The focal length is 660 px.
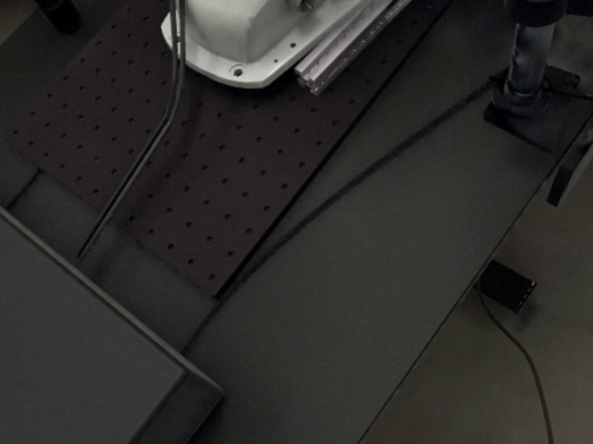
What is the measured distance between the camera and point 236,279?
1.880 feet

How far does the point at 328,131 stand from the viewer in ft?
1.983

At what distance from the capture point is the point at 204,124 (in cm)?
63.3

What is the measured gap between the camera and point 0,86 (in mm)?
720

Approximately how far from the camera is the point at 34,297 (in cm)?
49.4

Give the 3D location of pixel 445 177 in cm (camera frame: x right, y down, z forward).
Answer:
(12.8, -3.9, 57.6)

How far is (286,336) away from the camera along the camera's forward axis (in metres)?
0.543

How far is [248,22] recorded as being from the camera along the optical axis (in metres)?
0.570

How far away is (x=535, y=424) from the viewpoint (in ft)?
4.136

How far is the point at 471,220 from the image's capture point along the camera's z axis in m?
0.556
